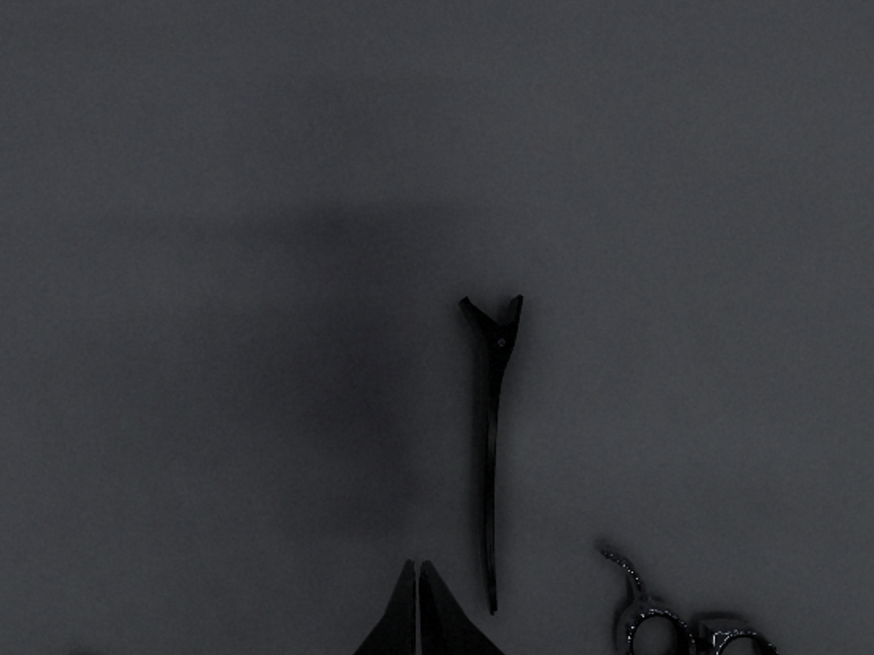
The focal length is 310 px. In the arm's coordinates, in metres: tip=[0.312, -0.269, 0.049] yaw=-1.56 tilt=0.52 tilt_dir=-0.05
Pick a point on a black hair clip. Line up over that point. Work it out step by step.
Black hair clip: at (499, 337)
Spot straight below the gripper: (412, 519)
Error right in the image ≈ 0.033 m
Error up in the image ≈ 0.068 m
Image right, in the arm's axes = (cos(yaw), sin(yaw)) = (cos(-1.56), sin(-1.56)) = (0.011, -1.000)
Image up, in the arm's axes = (-sin(yaw), cos(yaw)) = (1.000, 0.011)
Move = error right · image right + error up · image up = 0.033 · (0.011, -1.000) + 0.068 · (1.000, 0.011) = (0.068, -0.032) m
Goal = tip + move = (0.312, -0.269) + (0.068, -0.032) = (0.380, -0.301) m
Distance to move = √(0.068² + (-0.032)²) = 0.075 m
Lined up before moving (within 0.02 m)? 0.075 ≥ 0.02, so no
